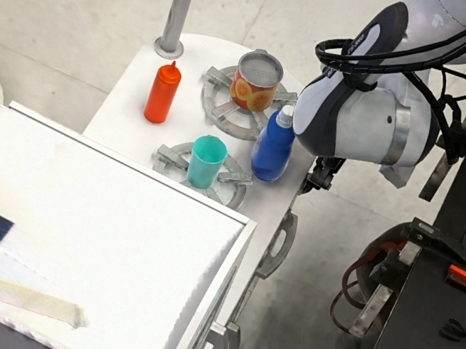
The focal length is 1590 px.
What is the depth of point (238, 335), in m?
2.233
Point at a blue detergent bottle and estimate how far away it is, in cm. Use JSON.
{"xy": [279, 152], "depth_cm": 217.7}
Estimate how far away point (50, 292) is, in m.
1.601
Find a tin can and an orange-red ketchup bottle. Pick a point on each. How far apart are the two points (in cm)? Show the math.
Tin can: pixel (255, 99), depth ≈ 224.3 cm
Orange-red ketchup bottle: pixel (155, 109), depth ≈ 222.3 cm
Offset across the image ≈ 14.1 cm
Depth offset = 224.3 - 222.3 = 2.0 cm
Distance = √(offset across the image² + depth offset²) = √(14.1² + 2.0²) = 14.2 cm
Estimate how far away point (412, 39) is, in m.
1.831
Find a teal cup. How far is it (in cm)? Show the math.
Pixel: (207, 170)
Opposite edges: (190, 155), (219, 169)
Span in pixels = √((219 - 190)² + (169 - 155)²) = 32 px
Actual span ≈ 4.4 cm
Distance = focal length × actual span / span in pixels = 1590 × 4.4 / 32 = 218.6 cm
